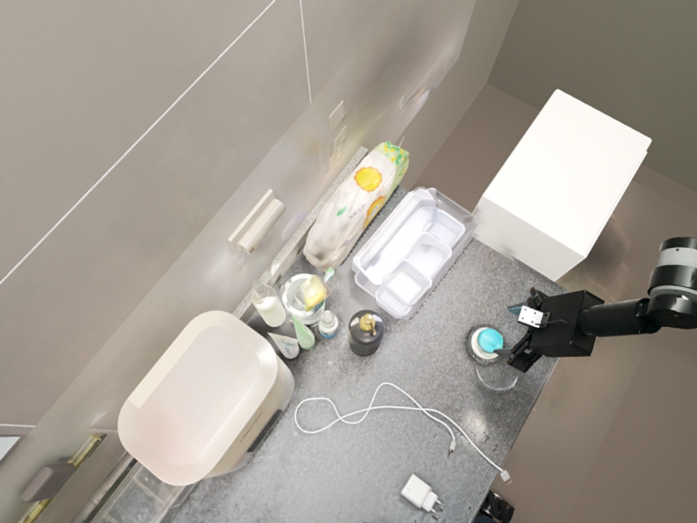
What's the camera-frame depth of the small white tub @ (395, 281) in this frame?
1.058 m.
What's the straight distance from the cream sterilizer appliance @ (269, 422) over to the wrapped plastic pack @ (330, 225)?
0.412 m.
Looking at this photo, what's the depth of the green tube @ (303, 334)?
0.942 m.
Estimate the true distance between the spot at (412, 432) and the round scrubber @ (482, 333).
0.249 m.
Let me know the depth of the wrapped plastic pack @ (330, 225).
1.036 m.
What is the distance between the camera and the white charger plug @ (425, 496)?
0.936 m.
